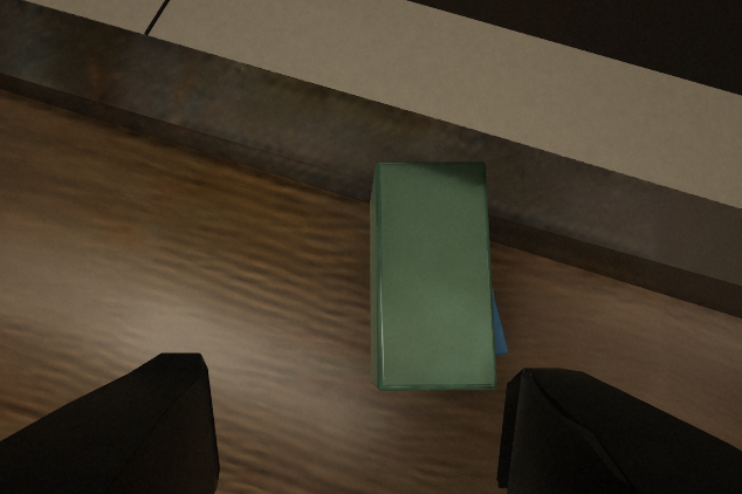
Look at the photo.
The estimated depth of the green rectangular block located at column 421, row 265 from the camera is 12 cm.
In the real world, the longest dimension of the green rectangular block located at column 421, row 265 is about 6 cm.
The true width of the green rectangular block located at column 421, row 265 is 3 cm.
